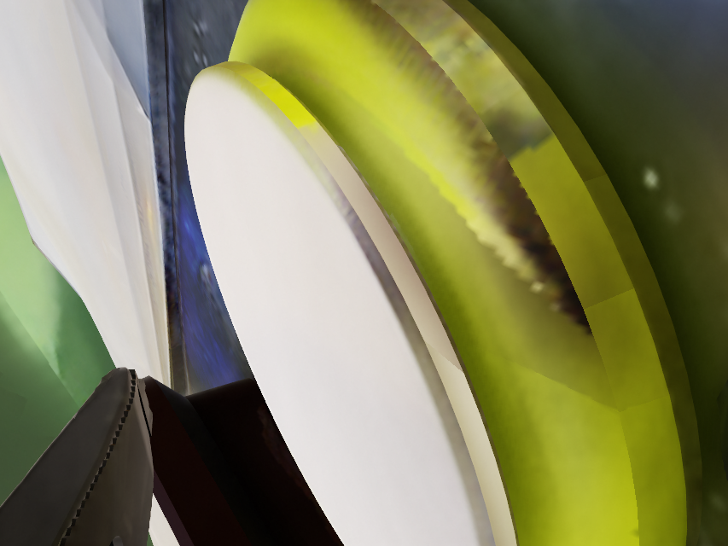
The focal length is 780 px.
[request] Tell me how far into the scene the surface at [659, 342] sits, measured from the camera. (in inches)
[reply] Approx. 3.6 in
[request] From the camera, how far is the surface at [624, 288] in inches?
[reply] Approx. 3.6 in
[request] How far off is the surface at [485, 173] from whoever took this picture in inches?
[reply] Approx. 3.7 in
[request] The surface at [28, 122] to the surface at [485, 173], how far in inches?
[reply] Approx. 17.3 in
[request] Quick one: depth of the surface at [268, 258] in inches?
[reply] Approx. 5.5 in
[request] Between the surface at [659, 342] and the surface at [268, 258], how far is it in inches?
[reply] Approx. 2.8 in
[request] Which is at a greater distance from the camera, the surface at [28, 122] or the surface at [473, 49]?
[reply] The surface at [28, 122]
